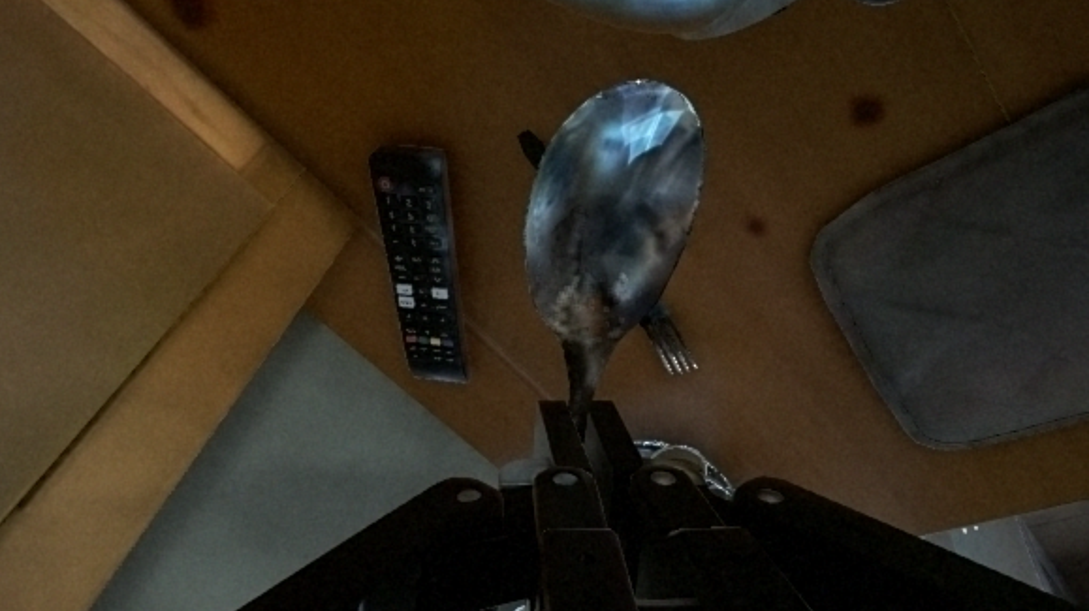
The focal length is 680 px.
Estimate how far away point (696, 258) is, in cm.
41.2
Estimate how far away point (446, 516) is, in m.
0.115
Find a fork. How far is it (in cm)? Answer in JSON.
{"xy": [659, 311], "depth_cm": 43.9}
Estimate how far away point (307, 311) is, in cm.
52.4
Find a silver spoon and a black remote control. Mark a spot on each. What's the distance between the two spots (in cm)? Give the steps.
Silver spoon: pixel (615, 250), depth ≈ 14.9 cm
Black remote control: pixel (420, 202), depth ≈ 39.8 cm
Difference across the image ≈ 10.7 cm
Depth difference = 39.8 - 14.9 = 24.9 cm
Distance = √(difference across the image² + depth difference²) = √(10.7² + 24.9²) = 27.1 cm
